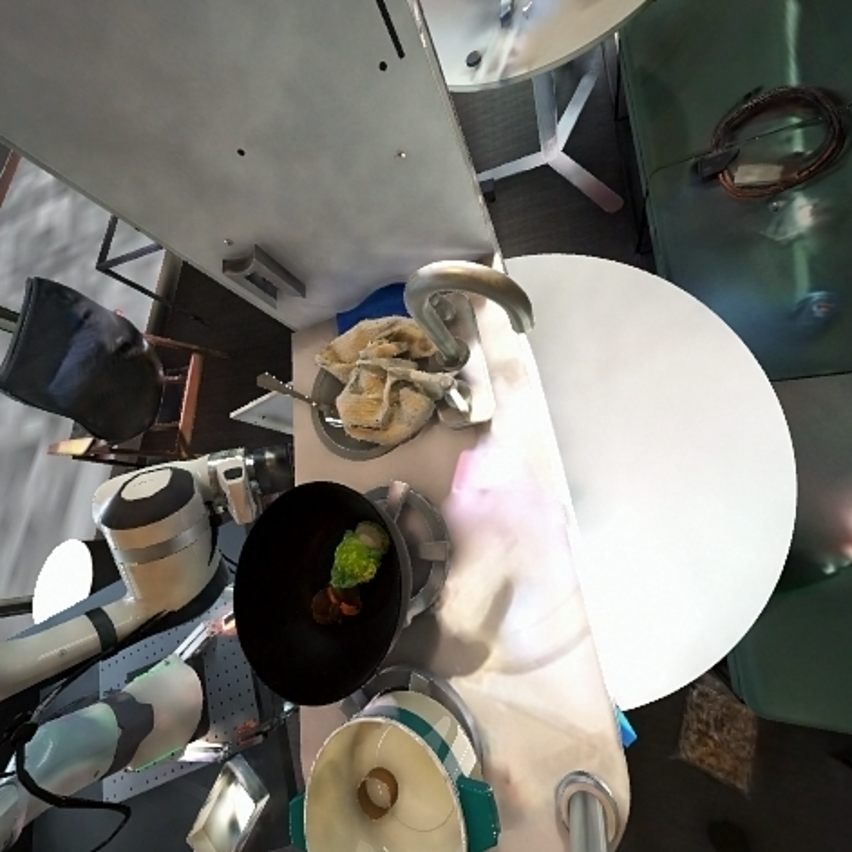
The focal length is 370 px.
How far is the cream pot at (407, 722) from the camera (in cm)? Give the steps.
Real size ≈ 12.7 cm
Edge pixels: (311, 771), (481, 771)
Size in the image = 481 − 311 = 170 px
Distance = focal length × real size / size in the image = 370 × 12.7 / 170 = 27.6 cm
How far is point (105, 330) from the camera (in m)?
1.698
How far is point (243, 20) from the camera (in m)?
0.218
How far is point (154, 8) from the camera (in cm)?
20.8
